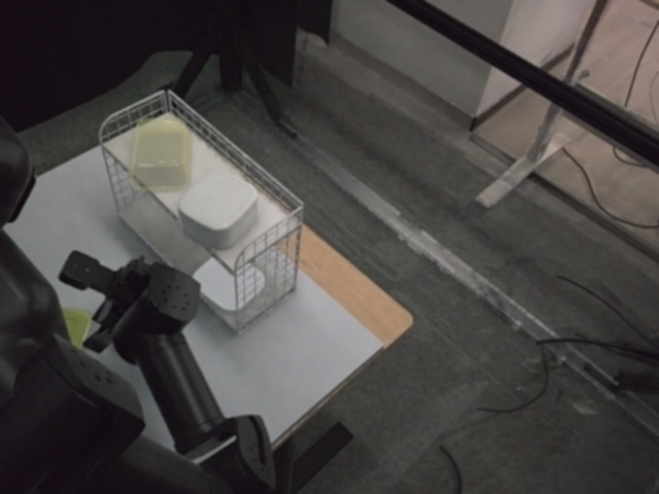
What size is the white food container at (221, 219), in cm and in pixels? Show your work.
True span ~ 13.8 cm
Edge pixels: (189, 239), (247, 182)
Span in the image = sqrt((247 - 189)**2 + (239 - 182)**2) = 81 px
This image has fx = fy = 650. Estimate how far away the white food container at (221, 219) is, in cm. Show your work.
Distance from the camera = focal length * true span / span in the image = 650 * 13.8 / 81 = 110.7 cm
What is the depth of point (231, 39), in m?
2.399
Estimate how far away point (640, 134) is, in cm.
141.9
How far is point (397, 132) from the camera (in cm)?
257.1
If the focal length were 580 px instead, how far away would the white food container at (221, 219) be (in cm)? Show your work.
Distance from the camera = focal length * true span / span in the image = 580 * 13.8 / 81 = 98.8 cm
